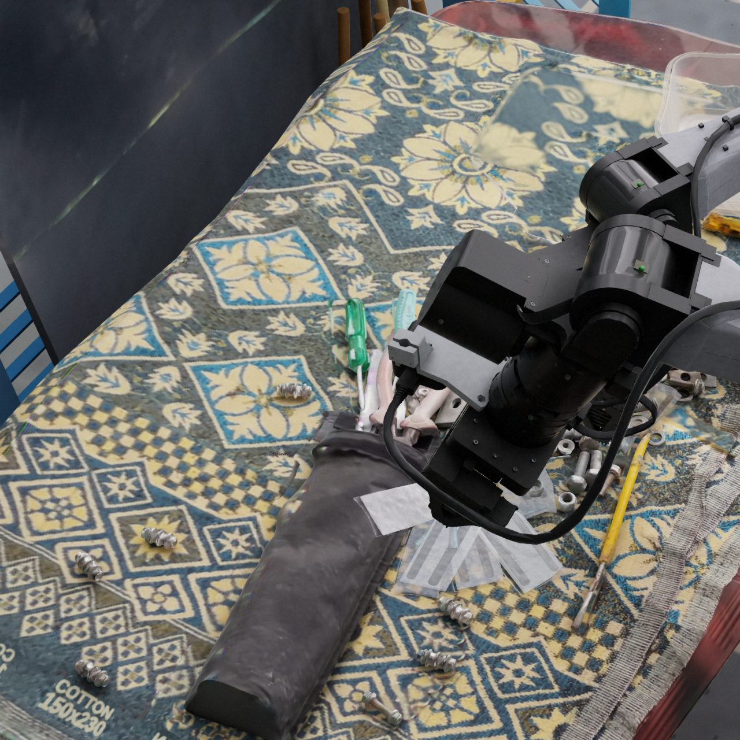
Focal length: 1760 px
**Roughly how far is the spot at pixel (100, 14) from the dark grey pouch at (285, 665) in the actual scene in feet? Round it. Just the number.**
4

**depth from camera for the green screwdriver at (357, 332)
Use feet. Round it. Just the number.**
6

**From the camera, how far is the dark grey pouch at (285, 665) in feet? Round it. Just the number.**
5

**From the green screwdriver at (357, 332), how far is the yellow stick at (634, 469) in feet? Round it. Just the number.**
1

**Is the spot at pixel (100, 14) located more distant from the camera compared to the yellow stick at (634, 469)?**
Yes.

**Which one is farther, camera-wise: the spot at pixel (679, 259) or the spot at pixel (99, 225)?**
spot at pixel (99, 225)

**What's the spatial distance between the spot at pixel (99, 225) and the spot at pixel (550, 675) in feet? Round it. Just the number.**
4

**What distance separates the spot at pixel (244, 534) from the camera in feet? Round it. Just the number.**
5

